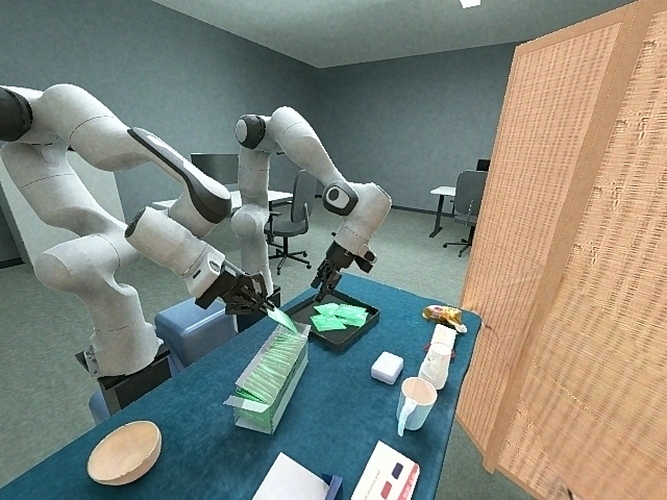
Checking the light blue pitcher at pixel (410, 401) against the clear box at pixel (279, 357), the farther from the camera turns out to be the clear box.
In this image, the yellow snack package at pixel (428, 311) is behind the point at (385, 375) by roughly 29.5cm.
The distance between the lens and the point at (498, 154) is 108.4cm.
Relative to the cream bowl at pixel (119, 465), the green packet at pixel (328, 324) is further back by 45.3cm.
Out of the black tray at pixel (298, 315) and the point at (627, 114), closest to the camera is the point at (627, 114).
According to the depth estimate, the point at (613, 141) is 74.5cm from the camera.
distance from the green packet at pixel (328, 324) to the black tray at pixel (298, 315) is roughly 13.5cm
